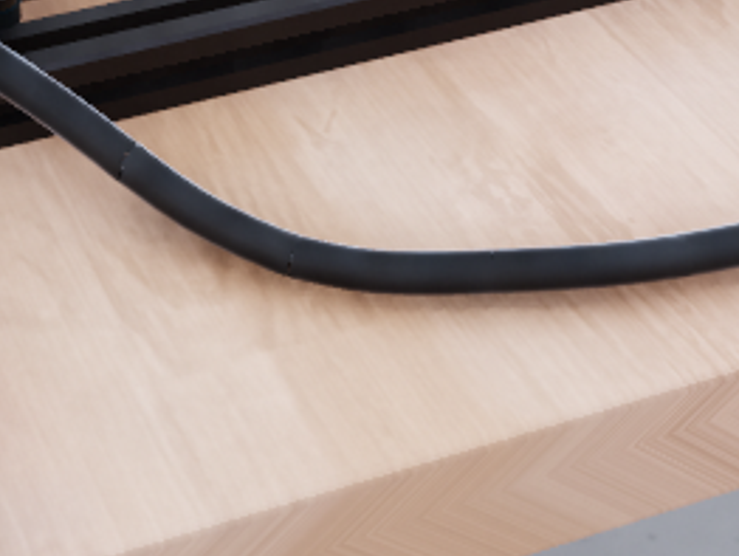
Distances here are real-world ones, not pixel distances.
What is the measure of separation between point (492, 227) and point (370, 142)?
3.8cm

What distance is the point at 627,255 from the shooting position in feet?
1.321

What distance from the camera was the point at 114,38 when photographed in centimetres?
43.2

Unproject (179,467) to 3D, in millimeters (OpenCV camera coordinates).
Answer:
(-35, 35, 363)

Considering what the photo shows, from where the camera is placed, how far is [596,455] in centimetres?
39.1

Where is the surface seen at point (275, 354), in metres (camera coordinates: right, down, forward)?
(-0.018, 0.015, 0.388)

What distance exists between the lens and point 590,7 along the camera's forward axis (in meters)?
0.485

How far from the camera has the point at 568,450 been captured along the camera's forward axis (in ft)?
1.266

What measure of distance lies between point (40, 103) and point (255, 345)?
6.9cm

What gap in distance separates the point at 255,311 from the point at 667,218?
0.092 meters

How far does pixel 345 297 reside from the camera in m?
0.402

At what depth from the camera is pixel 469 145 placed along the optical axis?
17.43 inches

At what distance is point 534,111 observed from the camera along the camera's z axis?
45.4cm

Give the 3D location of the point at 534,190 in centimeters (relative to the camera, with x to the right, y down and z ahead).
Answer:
(3.5, -1.9, 43.2)

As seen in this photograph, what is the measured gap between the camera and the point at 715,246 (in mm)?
407
